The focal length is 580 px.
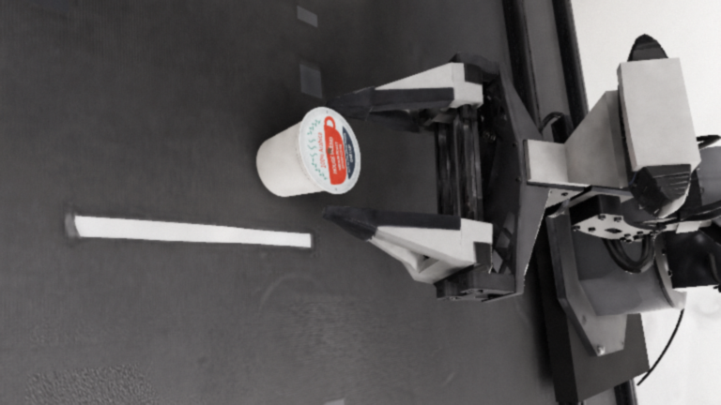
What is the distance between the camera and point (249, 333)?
0.32 m

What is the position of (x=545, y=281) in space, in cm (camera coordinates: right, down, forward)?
(18.4, 7.9, 57.6)

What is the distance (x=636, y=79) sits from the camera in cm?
28.7

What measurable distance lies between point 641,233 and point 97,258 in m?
0.33

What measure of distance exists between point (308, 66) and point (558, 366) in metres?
0.38

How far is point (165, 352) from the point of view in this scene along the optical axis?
0.28m

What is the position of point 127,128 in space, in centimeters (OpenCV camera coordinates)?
(-11.4, -3.6, 28.4)

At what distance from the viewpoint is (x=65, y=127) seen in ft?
0.86

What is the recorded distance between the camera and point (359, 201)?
1.351 feet

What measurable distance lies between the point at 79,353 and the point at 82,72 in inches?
5.03

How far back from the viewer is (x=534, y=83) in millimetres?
662

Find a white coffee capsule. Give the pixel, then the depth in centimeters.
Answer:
(289, 153), 32.1 centimeters

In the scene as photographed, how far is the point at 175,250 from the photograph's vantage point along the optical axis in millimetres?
292

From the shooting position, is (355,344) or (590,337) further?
(590,337)

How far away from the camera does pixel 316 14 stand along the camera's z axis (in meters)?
0.41

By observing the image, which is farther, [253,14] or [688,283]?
[688,283]

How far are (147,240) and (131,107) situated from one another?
0.07m

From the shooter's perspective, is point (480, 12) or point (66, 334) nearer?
point (66, 334)
